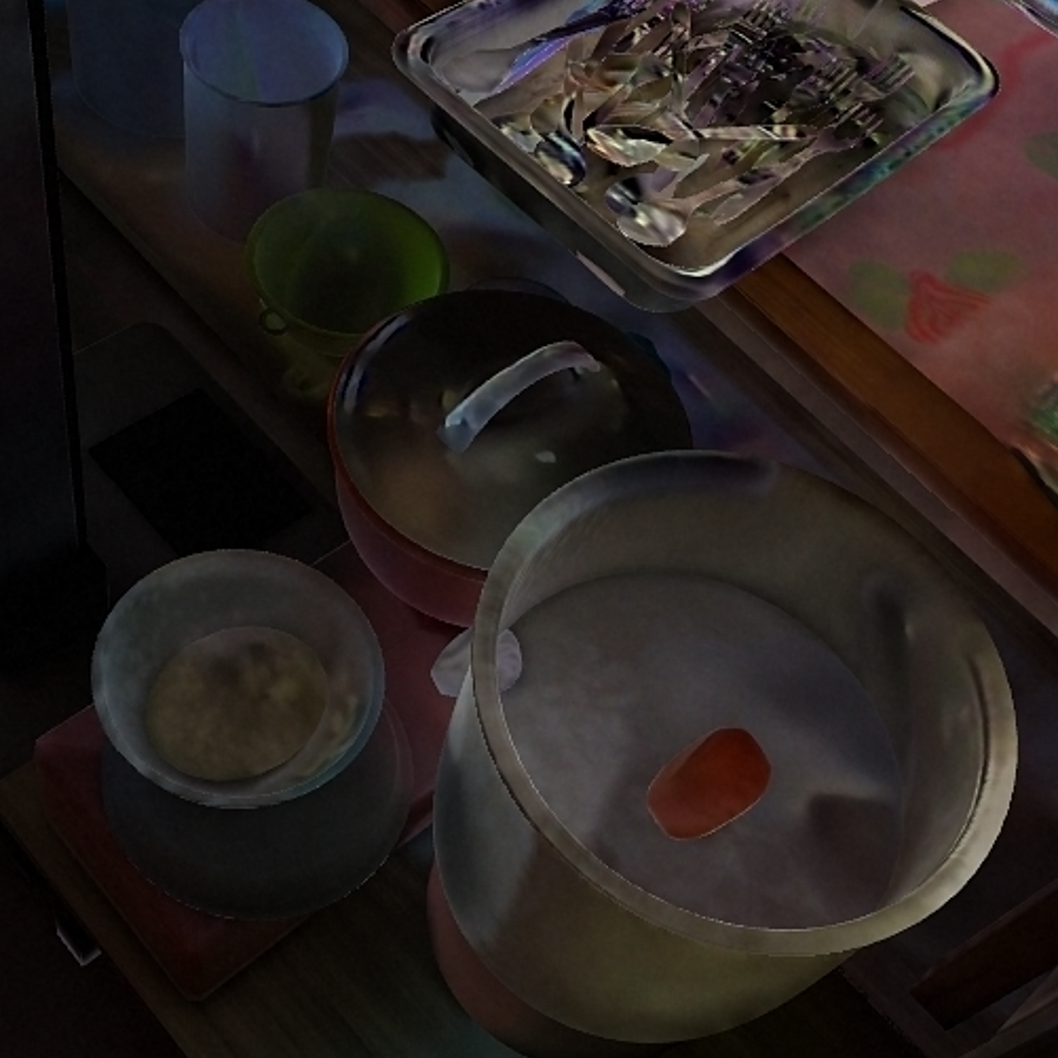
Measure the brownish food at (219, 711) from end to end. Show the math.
True size ≈ 13.9 cm
Endpoints: (152, 745), (318, 662)
Apparent size = sqrt((318 - 152)^2 + (745 - 662)^2) = 186 px
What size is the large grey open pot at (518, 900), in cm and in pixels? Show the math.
True size ≈ 40.1 cm
Endpoints: (441, 884), (952, 576)
Apparent size = sqrt((952 - 441)^2 + (884 - 576)^2) = 597 px
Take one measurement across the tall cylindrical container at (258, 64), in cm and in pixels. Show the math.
True size ≈ 15.3 cm
Endpoints: (185, 118), (335, 118)
Apparent size = 335 - 185 = 150 px
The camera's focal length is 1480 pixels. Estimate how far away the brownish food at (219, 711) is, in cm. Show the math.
Distance from the camera = focal length * true size / apparent size = 1480 * 13.9 / 186 = 110.6 cm
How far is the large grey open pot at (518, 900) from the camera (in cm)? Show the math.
Distance from the camera = focal length * true size / apparent size = 1480 * 40.1 / 597 = 99.4 cm
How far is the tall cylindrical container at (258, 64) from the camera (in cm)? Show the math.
Distance from the camera = focal length * true size / apparent size = 1480 * 15.3 / 150 = 151.0 cm
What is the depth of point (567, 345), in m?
1.145
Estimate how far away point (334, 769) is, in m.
1.030
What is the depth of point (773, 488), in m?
1.006
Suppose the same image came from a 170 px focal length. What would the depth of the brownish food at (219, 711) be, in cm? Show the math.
Distance from the camera = focal length * true size / apparent size = 170 * 13.9 / 186 = 12.7 cm
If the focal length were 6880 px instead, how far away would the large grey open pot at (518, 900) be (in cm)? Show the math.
Distance from the camera = focal length * true size / apparent size = 6880 * 40.1 / 597 = 462.1 cm
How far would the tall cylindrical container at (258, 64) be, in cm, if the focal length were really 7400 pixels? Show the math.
Distance from the camera = focal length * true size / apparent size = 7400 * 15.3 / 150 = 754.8 cm
